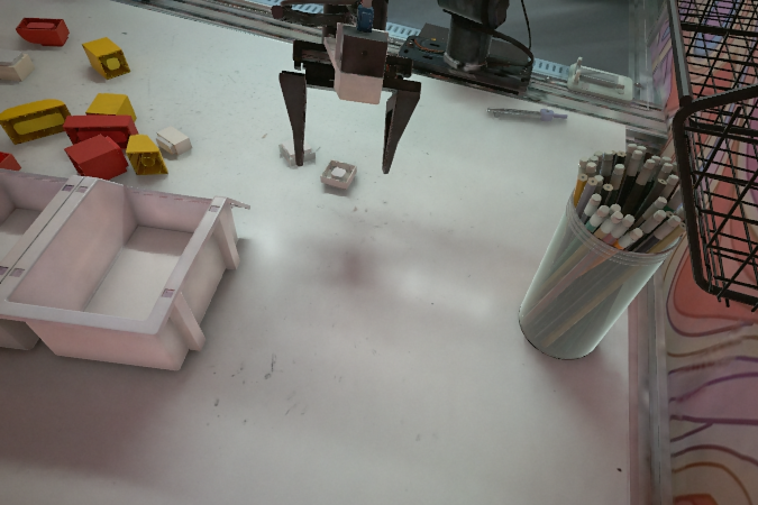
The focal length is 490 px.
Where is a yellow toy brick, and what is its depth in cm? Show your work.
Pixel: (104, 58)
Edge pixels: (90, 64), (122, 51)
Size in pixels = sqrt((122 - 90)**2 + (64 - 51)**2) = 35 px
Actual size ~ 4.7 cm
Depth = focal length * actual size / size in pixels = 490 * 4.7 / 35 = 65.8 cm
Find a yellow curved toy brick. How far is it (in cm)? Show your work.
Pixel: (17, 126)
Edge pixels: (30, 102), (40, 137)
Size in pixels = sqrt((40 - 30)**2 + (137 - 102)**2) = 36 px
Actual size ~ 3.8 cm
Depth = focal length * actual size / size in pixels = 490 * 3.8 / 36 = 51.7 cm
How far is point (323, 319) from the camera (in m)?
0.449
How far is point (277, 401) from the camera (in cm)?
39.7
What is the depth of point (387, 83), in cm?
42.0
